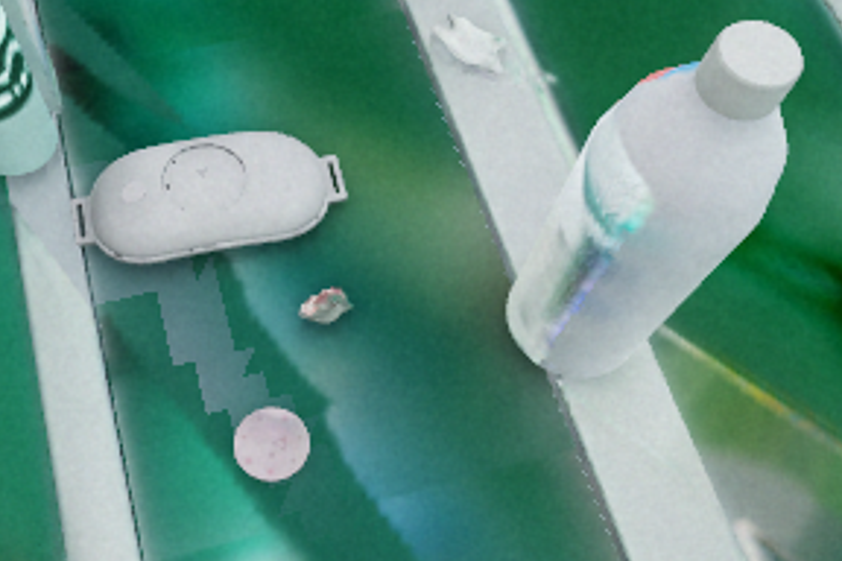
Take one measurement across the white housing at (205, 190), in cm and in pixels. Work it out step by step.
Real size ≈ 8.7 cm
Edge pixels: (196, 137), (216, 250)
Size in the image = √((216 - 196)² + (250 - 137)²) = 115 px
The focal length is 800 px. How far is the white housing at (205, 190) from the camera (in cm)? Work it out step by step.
Distance = focal length · real size / size in the image = 800 · 8.7 / 115 = 60.5 cm
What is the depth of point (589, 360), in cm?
52.6
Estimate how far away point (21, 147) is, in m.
0.565
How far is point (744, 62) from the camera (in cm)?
33.2
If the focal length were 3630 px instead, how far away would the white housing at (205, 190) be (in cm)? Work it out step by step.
Distance = focal length · real size / size in the image = 3630 · 8.7 / 115 = 274.6 cm
